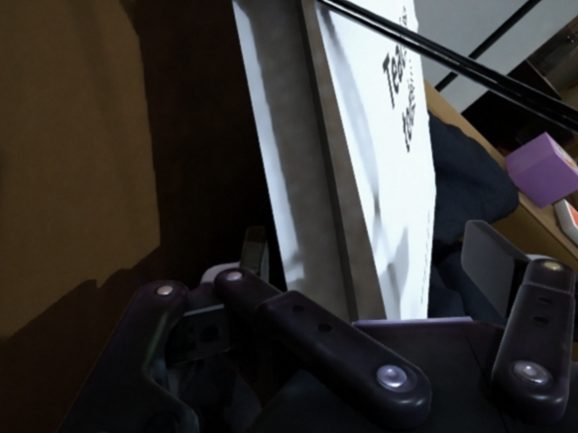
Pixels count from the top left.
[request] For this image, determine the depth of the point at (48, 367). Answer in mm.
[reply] 133
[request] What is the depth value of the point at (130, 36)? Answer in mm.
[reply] 106
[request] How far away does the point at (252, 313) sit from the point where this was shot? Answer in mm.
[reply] 99
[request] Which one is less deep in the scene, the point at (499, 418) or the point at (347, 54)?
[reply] point at (499, 418)
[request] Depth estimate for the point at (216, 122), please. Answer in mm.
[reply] 174
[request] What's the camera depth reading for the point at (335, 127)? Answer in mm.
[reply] 108
